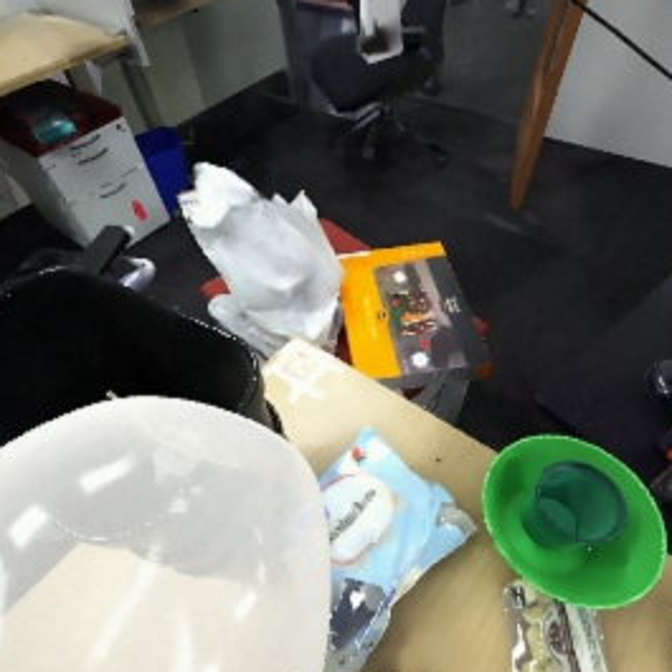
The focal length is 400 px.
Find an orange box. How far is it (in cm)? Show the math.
Location: (386, 310)
Edge pixels: (345, 325), (468, 308)
Apparent size = sqrt((468 - 345)**2 + (325 - 308)**2) = 124 px
Actual size ~ 25.3 cm
Depth = focal length * actual size / apparent size = 400 * 25.3 / 124 = 81.6 cm
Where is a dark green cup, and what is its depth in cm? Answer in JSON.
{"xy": [551, 510], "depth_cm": 43.2}
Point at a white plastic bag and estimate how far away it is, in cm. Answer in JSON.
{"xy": [285, 254], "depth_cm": 68.1}
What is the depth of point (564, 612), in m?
0.372
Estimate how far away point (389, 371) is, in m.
0.730
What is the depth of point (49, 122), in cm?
143.6
